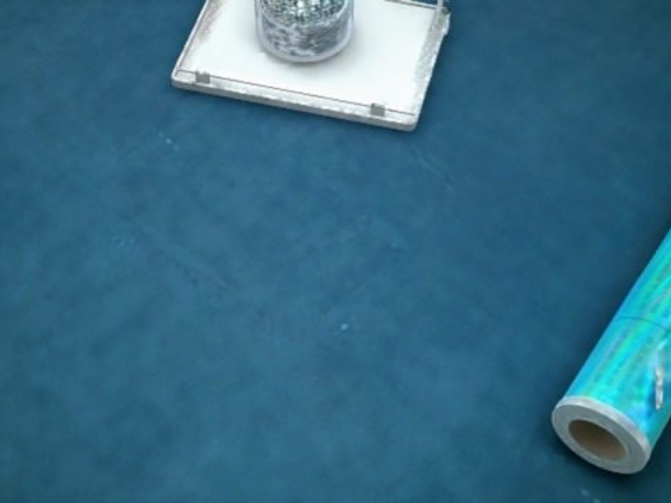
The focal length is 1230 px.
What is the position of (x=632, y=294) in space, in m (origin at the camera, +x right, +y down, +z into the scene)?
(0.141, 0.020, 0.588)

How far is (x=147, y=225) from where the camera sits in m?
0.652

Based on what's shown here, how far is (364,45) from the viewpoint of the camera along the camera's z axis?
724mm

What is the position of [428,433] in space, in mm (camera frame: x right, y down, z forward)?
(44, 86, 583)

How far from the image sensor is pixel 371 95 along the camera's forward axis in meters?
0.701

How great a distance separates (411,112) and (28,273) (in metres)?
0.227

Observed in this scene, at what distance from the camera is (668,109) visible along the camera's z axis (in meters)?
0.701

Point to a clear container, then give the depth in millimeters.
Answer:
(273, 35), 699 millimeters

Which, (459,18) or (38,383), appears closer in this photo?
(38,383)

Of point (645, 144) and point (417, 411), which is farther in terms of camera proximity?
point (645, 144)

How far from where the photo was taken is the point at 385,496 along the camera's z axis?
1.853ft

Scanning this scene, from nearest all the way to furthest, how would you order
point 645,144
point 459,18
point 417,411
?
point 417,411 → point 645,144 → point 459,18

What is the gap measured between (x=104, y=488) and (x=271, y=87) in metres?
0.254

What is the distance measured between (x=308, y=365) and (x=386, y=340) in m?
0.041

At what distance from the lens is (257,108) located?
2.294 feet

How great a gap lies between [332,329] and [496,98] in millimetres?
180

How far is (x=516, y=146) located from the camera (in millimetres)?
685

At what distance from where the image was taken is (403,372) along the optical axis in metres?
0.602
